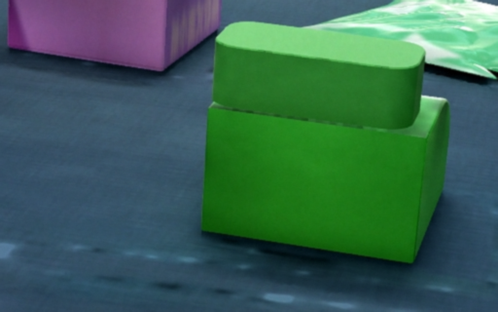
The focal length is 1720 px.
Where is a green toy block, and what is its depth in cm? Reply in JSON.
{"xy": [271, 145], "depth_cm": 49.1}
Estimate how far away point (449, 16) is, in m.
0.716
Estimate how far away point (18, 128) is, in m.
0.579
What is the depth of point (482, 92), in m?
0.651
